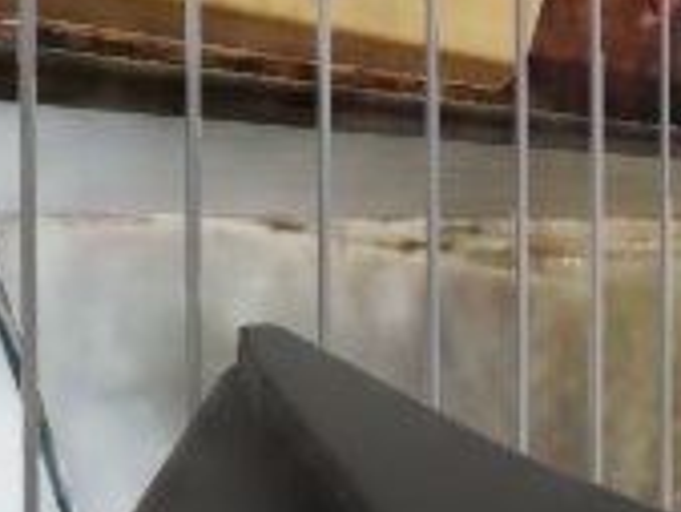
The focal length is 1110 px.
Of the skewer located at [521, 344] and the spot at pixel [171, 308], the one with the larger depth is the spot at pixel [171, 308].
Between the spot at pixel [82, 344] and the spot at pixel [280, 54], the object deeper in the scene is the spot at pixel [82, 344].
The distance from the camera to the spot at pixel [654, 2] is 16.6 inches.
